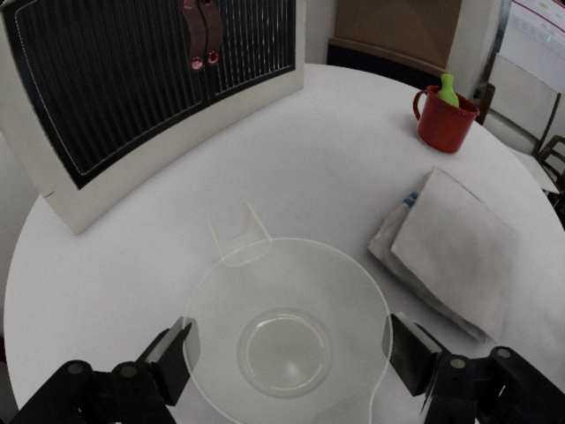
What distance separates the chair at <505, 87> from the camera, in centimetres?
71.7 cm.
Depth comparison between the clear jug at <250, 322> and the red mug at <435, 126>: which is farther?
The red mug.
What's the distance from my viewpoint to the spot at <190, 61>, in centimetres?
22.5 cm.
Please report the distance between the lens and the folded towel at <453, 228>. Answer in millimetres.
189 mm.
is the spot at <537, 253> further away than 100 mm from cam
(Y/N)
Y.
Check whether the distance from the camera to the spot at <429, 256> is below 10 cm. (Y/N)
N.
